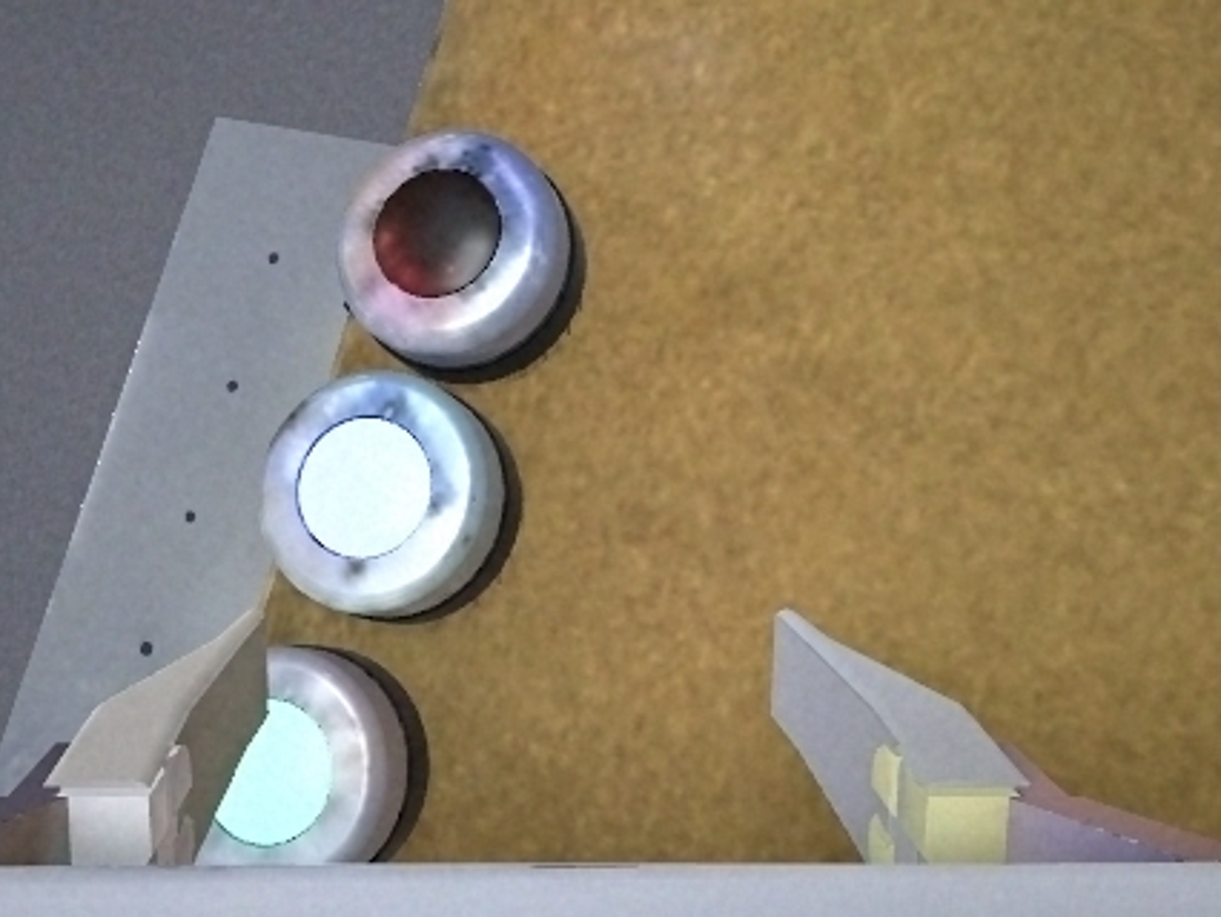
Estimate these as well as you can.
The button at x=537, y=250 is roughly 7 cm across.
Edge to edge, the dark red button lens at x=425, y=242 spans 4 cm.
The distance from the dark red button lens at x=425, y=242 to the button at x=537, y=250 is 3 cm.
